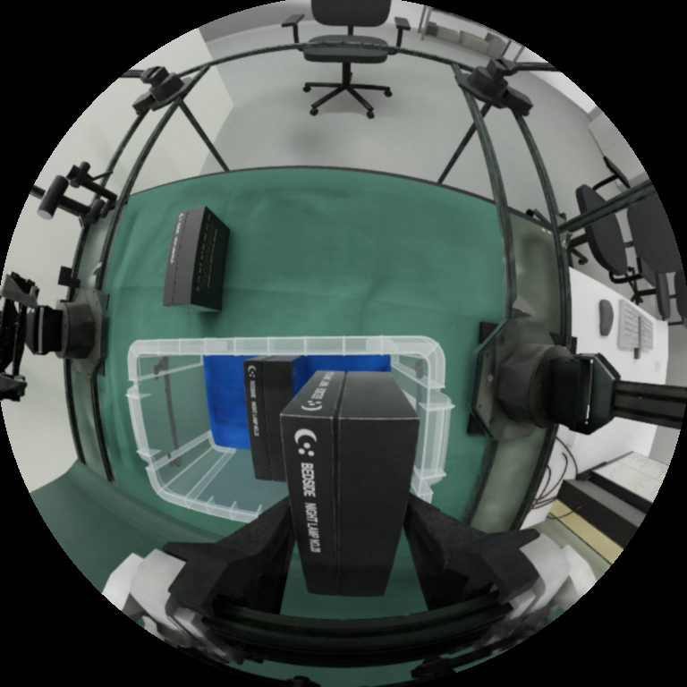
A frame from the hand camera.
> what depth is the dark grey box at (380, 446) at
A rough figure will do.
0.08 metres.
> Looking at this photo, what's the depth of the clear plastic case at (167, 405)? A rough figure will do.
0.23 metres.
> How far off is the surface at (233, 309) from whoever took this picture? A rough figure will do.
0.34 metres.
> Please tell me the depth of the surface at (455, 528) as seen from the camera. A rough figure will do.
0.07 metres.
> If I drew a straight line from the dark grey box at (380, 446) to the clear plastic case at (167, 405), how long would it be? A rough figure will do.
0.27 metres.
> How far from the surface at (465, 226) is the surface at (233, 309)? A rough figure will do.
0.41 metres.
> what depth is the surface at (391, 504) at
A rough figure will do.
0.09 metres.
